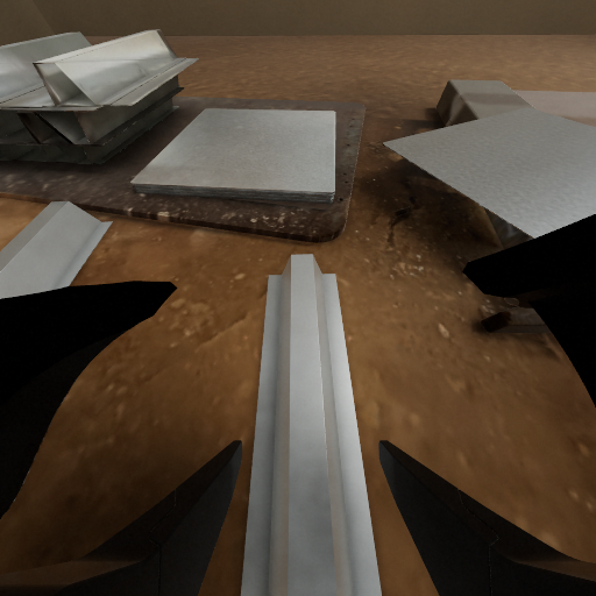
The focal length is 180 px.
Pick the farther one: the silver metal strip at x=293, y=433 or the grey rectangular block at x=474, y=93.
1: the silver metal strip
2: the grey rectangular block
2: the grey rectangular block
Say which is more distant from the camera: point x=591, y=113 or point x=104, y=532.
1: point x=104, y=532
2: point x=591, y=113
2: point x=591, y=113
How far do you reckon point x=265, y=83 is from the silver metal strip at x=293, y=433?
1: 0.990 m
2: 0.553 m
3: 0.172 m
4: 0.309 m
1: 0.990 m
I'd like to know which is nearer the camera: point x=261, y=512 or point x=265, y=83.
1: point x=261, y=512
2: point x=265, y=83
1: point x=261, y=512
